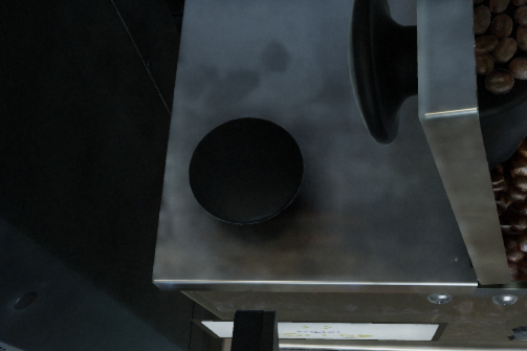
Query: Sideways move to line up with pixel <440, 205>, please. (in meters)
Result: right by 0.017 meters
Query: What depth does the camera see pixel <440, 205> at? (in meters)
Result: about 0.221 meters
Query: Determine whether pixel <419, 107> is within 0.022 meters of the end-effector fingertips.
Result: no
